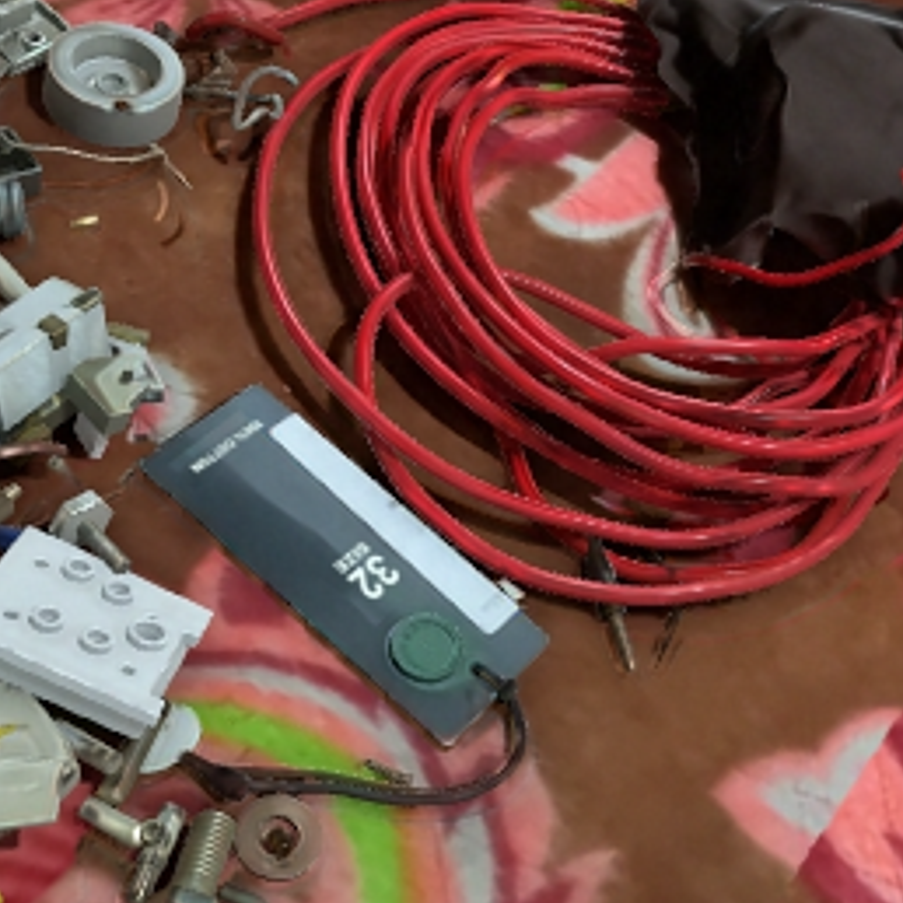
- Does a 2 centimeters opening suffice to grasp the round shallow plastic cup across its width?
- No
